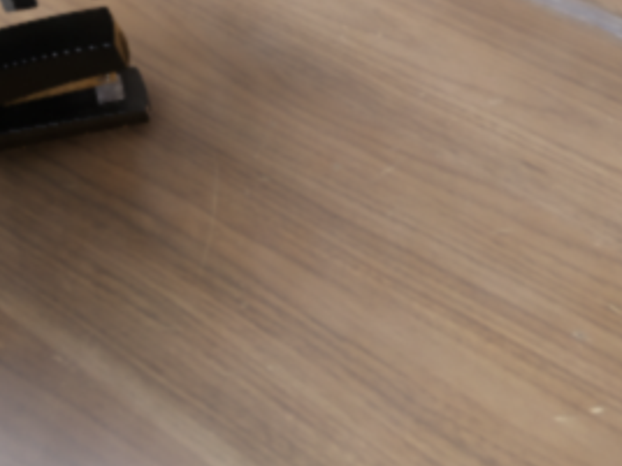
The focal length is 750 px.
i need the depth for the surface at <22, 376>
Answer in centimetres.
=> Roughly 33.9 centimeters
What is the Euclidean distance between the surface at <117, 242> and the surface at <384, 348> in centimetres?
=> Roughly 14.1 centimeters
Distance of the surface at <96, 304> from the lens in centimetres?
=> Roughly 35.8 centimeters
